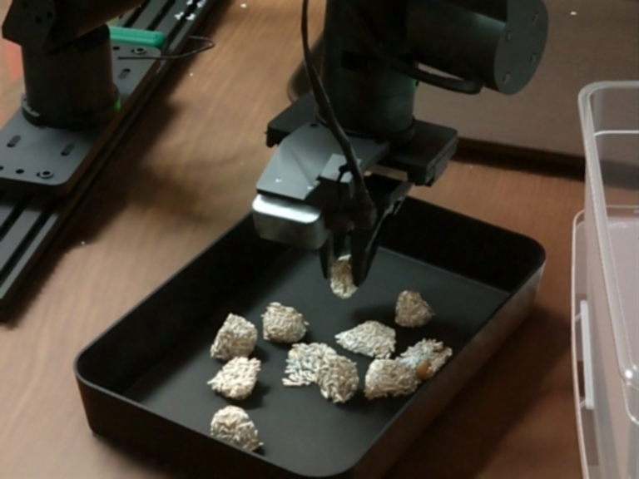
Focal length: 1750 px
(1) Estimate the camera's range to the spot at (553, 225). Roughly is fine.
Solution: 119 cm
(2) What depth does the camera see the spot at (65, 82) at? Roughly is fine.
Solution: 120 cm
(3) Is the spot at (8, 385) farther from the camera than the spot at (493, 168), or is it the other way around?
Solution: the spot at (493, 168)
